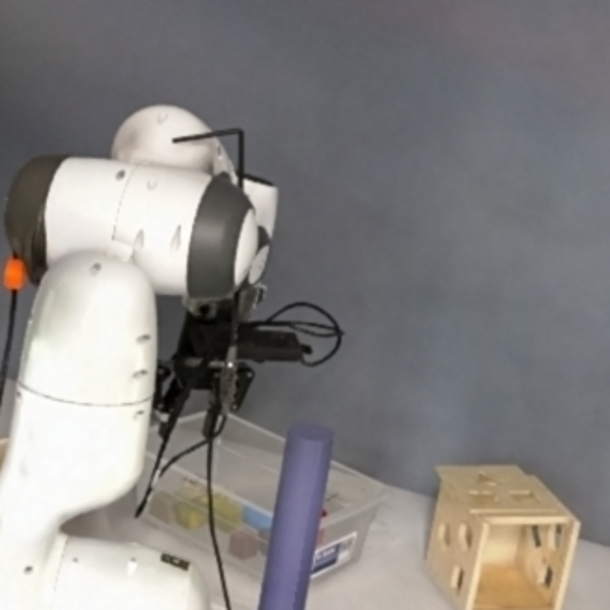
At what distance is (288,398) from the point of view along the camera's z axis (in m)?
2.163

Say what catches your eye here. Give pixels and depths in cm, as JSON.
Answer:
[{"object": "wooden toy box", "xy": [472, 549], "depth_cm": 175.3}]

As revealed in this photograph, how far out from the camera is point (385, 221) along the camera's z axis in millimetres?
2036

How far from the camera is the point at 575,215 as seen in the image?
1.932 meters

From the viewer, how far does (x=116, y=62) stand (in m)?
2.131

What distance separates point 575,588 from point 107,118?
1.003 m

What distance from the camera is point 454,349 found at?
2.045m

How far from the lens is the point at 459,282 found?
6.619 ft

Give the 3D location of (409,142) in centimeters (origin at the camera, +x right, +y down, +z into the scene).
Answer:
(15.3, -23.6, 199.5)

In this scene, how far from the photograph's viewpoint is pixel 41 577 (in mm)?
1145

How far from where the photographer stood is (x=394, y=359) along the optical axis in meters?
2.083

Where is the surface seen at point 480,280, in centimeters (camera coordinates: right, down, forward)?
(25.8, -3.6, 200.6)
